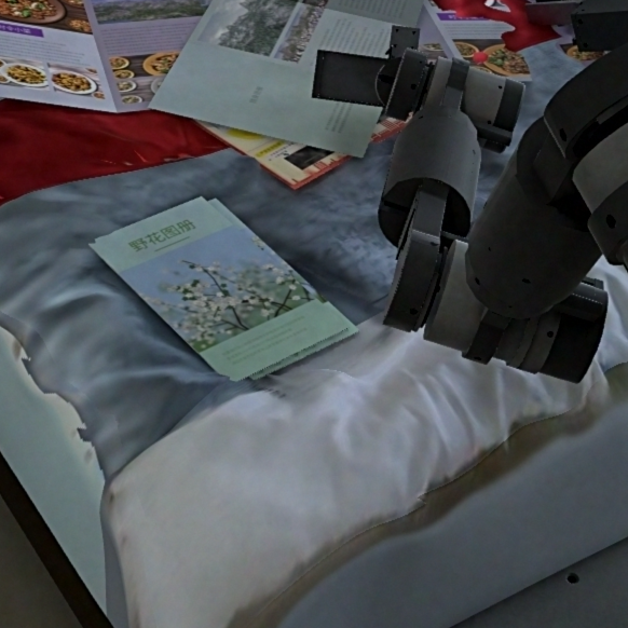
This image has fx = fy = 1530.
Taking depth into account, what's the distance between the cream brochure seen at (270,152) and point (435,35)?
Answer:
Straight line: 0.29 m.
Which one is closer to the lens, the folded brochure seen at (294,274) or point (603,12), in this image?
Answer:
the folded brochure seen at (294,274)
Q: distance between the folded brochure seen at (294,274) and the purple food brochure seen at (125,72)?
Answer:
I'd say 0.34 m.
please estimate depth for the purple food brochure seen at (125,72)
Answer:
About 1.56 m from the camera.
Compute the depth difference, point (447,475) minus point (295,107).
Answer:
Estimated -0.32 m.
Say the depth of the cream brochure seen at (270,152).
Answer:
Close to 1.48 m.
